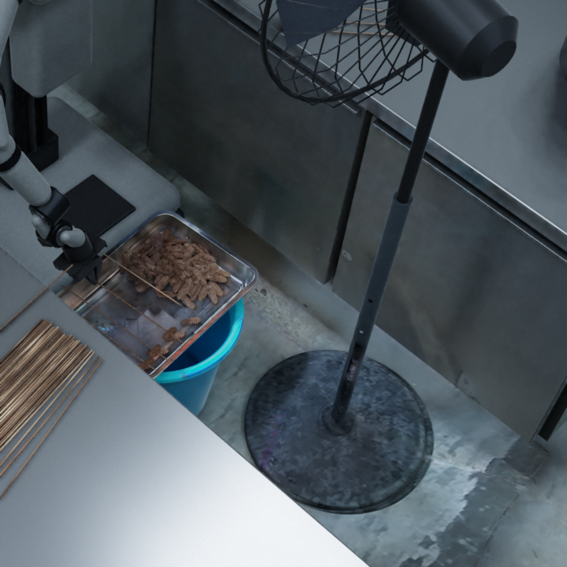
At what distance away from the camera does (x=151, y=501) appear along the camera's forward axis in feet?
6.44

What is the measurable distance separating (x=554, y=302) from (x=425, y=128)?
0.55m

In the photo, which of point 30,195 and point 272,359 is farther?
point 272,359

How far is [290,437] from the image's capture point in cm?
293.5

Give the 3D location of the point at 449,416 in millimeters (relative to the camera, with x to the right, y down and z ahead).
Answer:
(397, 317, 3063)

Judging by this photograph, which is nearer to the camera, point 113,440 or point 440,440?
point 113,440

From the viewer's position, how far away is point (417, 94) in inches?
100.95

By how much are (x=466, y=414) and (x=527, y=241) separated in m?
0.71

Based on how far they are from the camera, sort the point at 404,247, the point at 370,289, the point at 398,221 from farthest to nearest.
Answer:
1. the point at 404,247
2. the point at 370,289
3. the point at 398,221

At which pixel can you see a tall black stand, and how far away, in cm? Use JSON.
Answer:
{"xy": [351, 420], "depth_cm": 297.0}

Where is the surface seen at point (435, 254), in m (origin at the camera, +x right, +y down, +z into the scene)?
(0.320, -0.061, 2.698)

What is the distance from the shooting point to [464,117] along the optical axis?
2.54m

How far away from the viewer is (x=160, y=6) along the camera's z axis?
285.8 centimetres

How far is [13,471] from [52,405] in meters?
0.13

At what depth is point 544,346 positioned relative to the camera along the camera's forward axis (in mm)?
2630

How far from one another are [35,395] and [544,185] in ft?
3.45

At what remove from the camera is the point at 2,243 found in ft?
9.76

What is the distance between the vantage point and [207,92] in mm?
2923
